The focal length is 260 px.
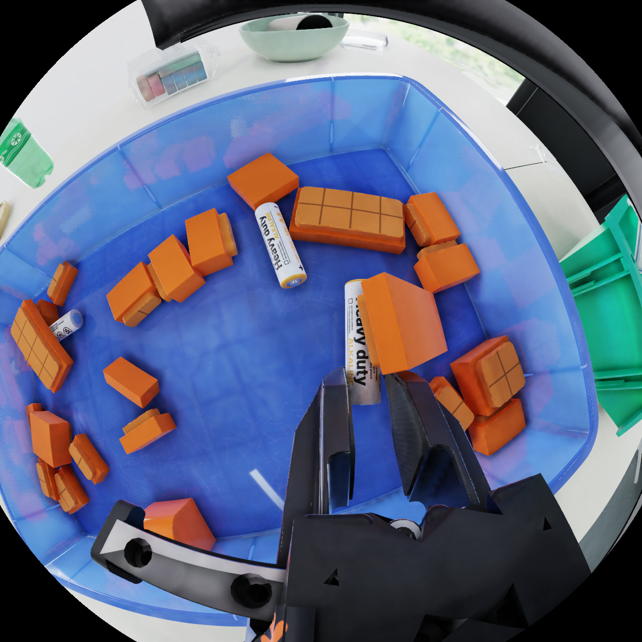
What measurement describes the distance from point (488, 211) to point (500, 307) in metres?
0.05

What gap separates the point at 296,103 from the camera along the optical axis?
0.358ft

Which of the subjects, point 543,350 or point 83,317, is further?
point 83,317

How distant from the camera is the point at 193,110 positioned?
9.0 centimetres

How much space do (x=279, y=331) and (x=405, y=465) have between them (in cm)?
8.8

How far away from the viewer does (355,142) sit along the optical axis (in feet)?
0.49

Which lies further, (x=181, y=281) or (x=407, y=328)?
(x=181, y=281)

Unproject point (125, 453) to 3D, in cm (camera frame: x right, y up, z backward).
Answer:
(-12.1, -8.2, -11.0)

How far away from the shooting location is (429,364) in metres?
0.13

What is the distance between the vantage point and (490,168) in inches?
3.51

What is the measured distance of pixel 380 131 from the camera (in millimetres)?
145

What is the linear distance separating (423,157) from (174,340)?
0.611 feet

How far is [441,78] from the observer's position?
21.0cm

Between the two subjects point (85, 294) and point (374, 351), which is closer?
point (374, 351)

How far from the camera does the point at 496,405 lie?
0.330ft

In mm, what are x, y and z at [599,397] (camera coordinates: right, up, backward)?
(254, -70, -124)

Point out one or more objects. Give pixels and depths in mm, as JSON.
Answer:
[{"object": "square orange brick", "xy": [271, 181], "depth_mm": 131}, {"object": "long orange brick", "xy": [403, 307], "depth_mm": 84}, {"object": "clear package", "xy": [146, 90], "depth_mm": 157}, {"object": "small orange brick", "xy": [456, 266], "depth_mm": 123}]

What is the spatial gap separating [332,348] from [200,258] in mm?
83
